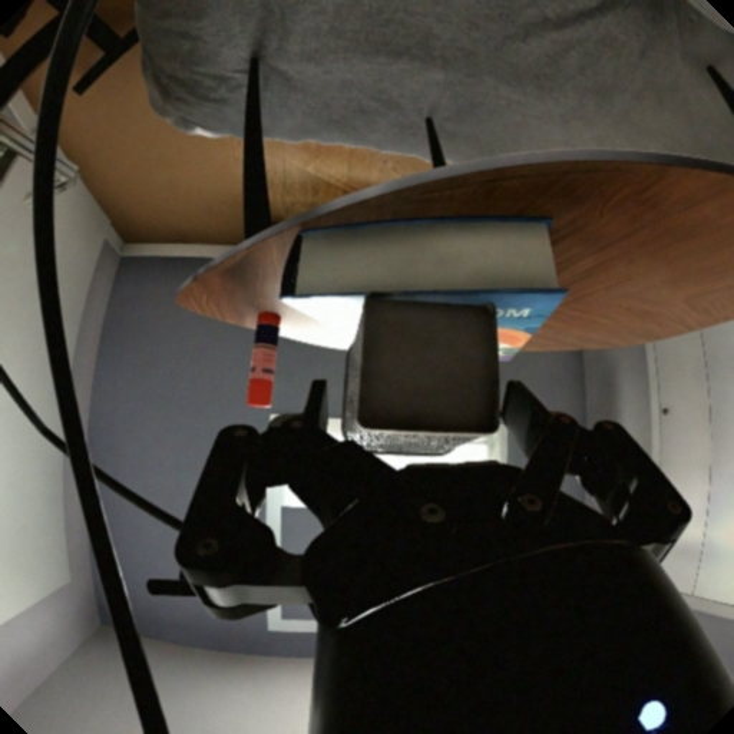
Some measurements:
Tell me how far into the scene the glue stick at (264, 373) sits, measured from the camera. around 36.0 cm
Of the spot at pixel (63, 235) and the spot at pixel (544, 260), which sits deeper in the scene? the spot at pixel (63, 235)
What's the distance between the blue colourful book at (502, 274) and the glue stick at (264, 373)? around 26.9 cm
between the spot at pixel (591, 453) and the blue colourful book at (502, 274) which is further from camera the blue colourful book at (502, 274)
How far does the mesh pencil holder at (452, 364) lie from the point of view of this shot? around 18.0 cm
Is the spot at pixel (347, 25) farther from the camera than the spot at pixel (311, 551)? yes
How far apart, point to point, are the spot at pixel (311, 551) and the mesh pencil holder at (452, 364)? around 13.2 cm
Please report the distance between the lens and the spot at pixel (521, 526). around 6.9 cm
